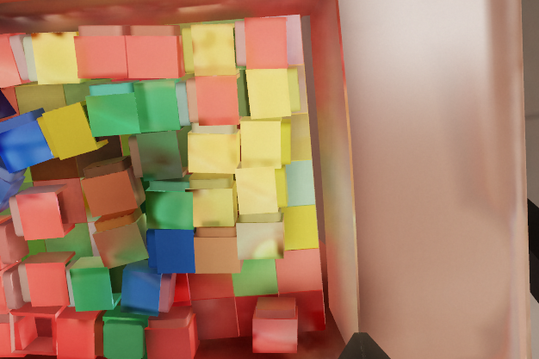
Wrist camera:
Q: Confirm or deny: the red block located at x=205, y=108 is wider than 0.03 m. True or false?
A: false
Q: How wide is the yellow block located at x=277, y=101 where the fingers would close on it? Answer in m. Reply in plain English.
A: About 0.016 m.
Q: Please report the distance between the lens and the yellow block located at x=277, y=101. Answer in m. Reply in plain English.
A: It's about 0.220 m away.
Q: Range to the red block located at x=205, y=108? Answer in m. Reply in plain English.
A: That's 0.220 m.
